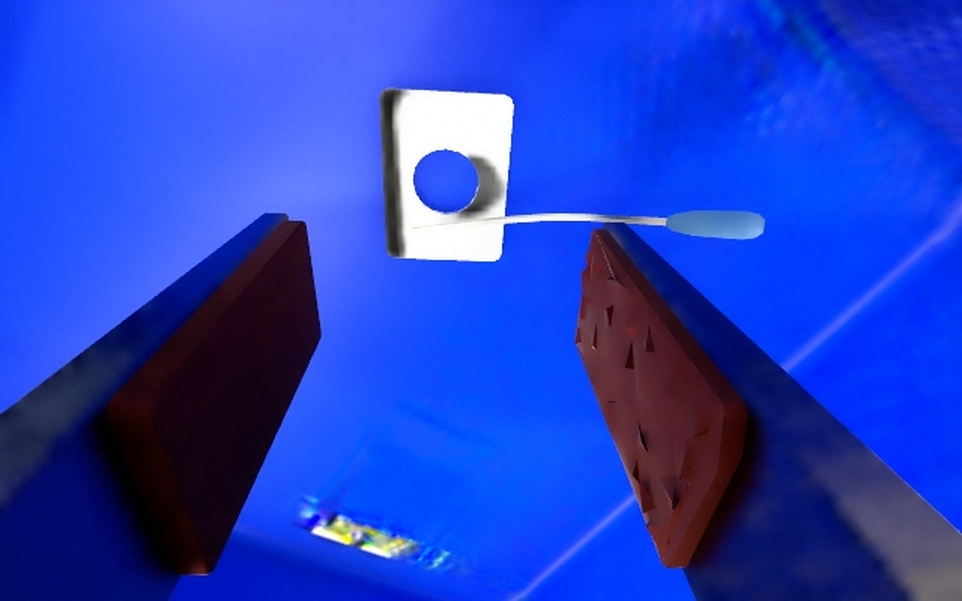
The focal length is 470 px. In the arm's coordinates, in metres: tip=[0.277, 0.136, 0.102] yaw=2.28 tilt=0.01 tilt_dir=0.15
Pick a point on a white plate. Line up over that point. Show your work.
White plate: at (453, 119)
Spot straight below the gripper: (451, 205)
Gap right in the picture ≈ 0.000 m
Gap up in the picture ≈ 0.020 m
Picture right, in the arm's axes = (cos(yaw), sin(yaw)) = (cos(2.28), sin(2.28)) = (-0.651, 0.759)
Picture up, in the arm's axes = (-sin(yaw), cos(yaw)) = (-0.759, -0.651)
Move = gap right · picture right + gap up · picture up = 0.000 · (-0.651, 0.759) + 0.020 · (-0.759, -0.651) = (-0.015, -0.013) m
New position = tip + move = (0.277, 0.136) + (-0.015, -0.013) = (0.262, 0.123) m
Length of the move = √((-0.015)² + (-0.013)²) = 0.01985 m
Lined up already (within 0.02 m)? 0.01985 < 0.02, so yes
